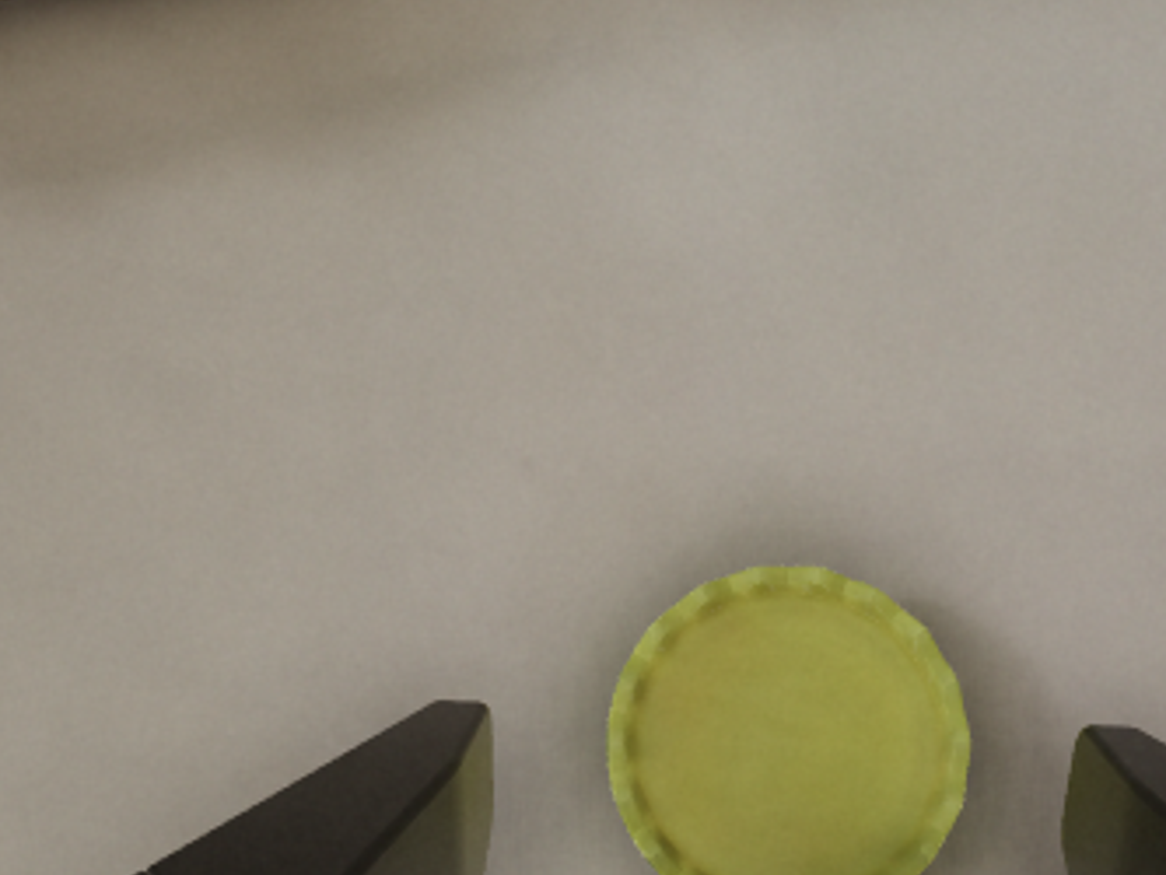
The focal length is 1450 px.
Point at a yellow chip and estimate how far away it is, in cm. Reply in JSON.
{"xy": [796, 726], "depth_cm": 12.8}
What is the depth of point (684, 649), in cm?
12.9
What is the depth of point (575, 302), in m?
0.14
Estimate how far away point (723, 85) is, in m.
0.14
